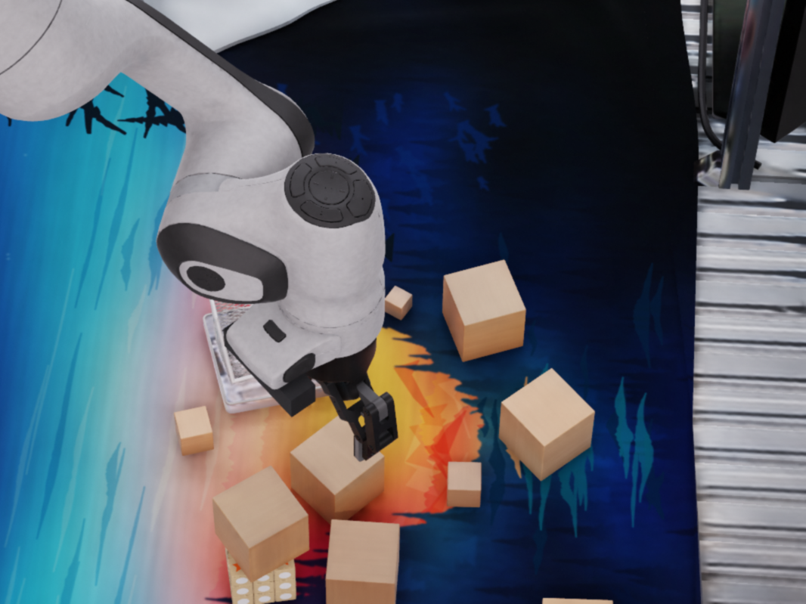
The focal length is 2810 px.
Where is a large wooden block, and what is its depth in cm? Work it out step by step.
Position in the image: (558, 413)
Endpoints: (514, 454), (577, 393)
Size in pixels = √((577 − 514)² + (454 − 393)²) = 88 px
Physical size ≈ 8.2 cm
Distance = focal length × physical size / size in pixels = 2810 × 8.2 / 88 = 261.8 cm
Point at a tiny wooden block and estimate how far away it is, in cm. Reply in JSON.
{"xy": [397, 308], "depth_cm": 261.2}
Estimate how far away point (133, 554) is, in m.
2.486
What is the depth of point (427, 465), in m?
2.534
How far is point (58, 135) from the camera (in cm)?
275.6
